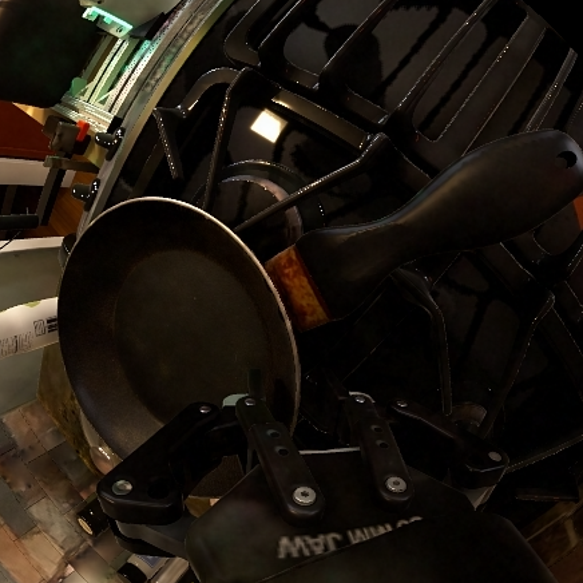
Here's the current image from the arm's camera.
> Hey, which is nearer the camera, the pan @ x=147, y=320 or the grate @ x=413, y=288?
the grate
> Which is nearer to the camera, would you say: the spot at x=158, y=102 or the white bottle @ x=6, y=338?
the white bottle @ x=6, y=338
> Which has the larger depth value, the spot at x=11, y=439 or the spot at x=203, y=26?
the spot at x=11, y=439
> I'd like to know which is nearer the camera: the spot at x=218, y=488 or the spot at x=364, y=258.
the spot at x=364, y=258
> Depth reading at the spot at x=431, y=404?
8.0 inches
